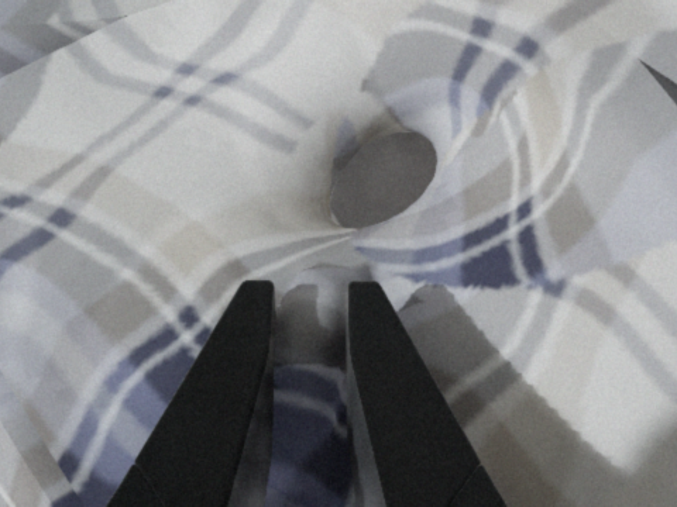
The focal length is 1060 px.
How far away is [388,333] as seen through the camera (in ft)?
0.416

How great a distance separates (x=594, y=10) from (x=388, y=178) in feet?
0.402

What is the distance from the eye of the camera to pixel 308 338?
0.448ft

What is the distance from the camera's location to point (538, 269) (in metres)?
0.144

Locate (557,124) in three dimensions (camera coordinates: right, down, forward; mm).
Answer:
(31, -18, 149)

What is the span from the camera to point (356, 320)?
0.129m

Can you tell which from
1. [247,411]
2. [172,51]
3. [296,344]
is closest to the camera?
[247,411]

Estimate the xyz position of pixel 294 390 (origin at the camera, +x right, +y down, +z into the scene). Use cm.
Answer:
(-0.6, 1.7, 13.4)

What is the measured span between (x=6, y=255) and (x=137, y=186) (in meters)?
0.023

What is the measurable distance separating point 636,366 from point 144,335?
0.071 meters

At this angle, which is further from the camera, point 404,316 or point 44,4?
point 44,4

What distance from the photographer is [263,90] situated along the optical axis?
0.177m

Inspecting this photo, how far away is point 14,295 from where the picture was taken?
16.3 cm

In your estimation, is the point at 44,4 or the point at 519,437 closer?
the point at 519,437

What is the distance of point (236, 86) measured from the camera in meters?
0.177

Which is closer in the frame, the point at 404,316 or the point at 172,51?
the point at 404,316

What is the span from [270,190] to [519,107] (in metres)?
0.044

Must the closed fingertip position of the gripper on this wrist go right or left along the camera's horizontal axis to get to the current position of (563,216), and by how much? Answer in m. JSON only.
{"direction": "right", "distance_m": 0.035}

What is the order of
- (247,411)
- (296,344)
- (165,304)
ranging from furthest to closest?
(165,304) → (296,344) → (247,411)

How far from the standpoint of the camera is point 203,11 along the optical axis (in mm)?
184

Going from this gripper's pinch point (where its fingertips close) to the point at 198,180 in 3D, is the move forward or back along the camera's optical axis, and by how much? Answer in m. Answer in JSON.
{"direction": "forward", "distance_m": 0.030}

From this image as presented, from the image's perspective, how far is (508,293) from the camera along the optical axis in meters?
0.146

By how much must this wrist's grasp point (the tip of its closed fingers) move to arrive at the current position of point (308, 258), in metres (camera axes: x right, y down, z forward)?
(0.000, -0.006, 0.022)

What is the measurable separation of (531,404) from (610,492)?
1.5cm

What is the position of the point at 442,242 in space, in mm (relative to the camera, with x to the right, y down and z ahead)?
(15, -2, 158)

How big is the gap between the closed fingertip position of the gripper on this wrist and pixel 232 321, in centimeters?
1.5

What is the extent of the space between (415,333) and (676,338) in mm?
36
